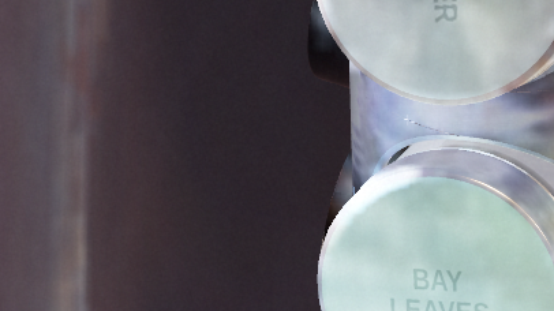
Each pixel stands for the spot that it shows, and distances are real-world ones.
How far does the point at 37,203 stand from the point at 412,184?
10.8 cm

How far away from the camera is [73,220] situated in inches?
19.06

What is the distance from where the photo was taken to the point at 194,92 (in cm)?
58.1

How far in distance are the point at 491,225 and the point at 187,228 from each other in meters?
0.210

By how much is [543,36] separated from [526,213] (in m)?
0.035

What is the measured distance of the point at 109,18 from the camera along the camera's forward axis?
21.30 inches

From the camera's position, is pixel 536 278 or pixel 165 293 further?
pixel 165 293

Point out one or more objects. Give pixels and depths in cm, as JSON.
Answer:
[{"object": "spice jar", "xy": [437, 299], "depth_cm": 38.0}]

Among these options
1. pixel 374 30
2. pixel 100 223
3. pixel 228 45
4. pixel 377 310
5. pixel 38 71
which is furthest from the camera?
pixel 228 45

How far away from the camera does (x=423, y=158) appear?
382mm

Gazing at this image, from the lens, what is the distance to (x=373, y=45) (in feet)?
1.182

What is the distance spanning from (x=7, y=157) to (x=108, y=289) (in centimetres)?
9.3

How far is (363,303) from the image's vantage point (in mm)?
385

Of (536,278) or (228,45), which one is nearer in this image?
(536,278)

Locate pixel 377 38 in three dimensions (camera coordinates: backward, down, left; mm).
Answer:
(-360, -19, -16)

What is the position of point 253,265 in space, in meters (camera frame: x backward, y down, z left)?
(-0.597, 0.029, 0.006)

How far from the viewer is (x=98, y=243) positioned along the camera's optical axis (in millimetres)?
528

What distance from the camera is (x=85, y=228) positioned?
0.510 meters
